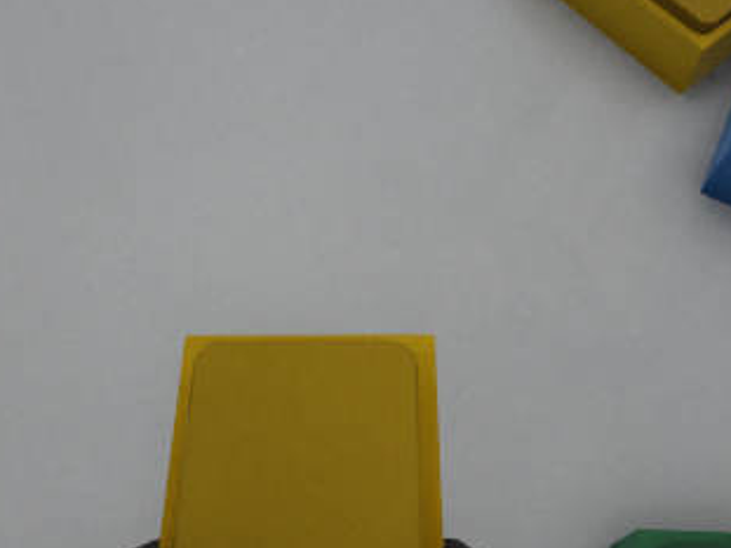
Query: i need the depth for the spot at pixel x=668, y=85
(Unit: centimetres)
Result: 22.4 cm
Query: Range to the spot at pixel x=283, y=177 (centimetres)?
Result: 21.1 cm
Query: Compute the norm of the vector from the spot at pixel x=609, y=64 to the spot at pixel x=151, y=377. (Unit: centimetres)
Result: 14.5 cm
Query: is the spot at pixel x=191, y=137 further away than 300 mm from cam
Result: no
